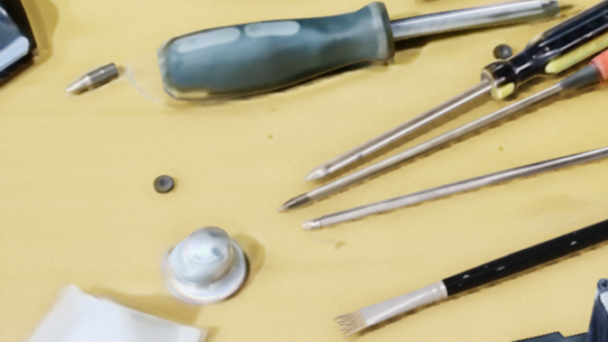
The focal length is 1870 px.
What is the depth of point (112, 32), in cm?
89.3
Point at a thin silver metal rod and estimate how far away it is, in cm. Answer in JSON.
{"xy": [588, 157], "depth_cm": 82.9}
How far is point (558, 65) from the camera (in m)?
0.859
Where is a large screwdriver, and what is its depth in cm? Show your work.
Pixel: (247, 63)
Edge pixels: (160, 72), (581, 5)
Apparent size = sqrt((581 - 160)^2 + (72 - 5)^2) = 426 px
True size: about 20.2 cm
Depth = focal length * true size / apparent size = 1870 * 20.2 / 426 = 88.7 cm
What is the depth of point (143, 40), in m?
0.889
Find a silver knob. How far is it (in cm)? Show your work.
Pixel: (195, 259)
Edge pixels: (176, 294), (233, 238)
Apparent size = sqrt((233 - 176)^2 + (294 - 238)^2) = 80 px
True size: about 3.4 cm
Depth = focal length * true size / apparent size = 1870 * 3.4 / 80 = 79.5 cm
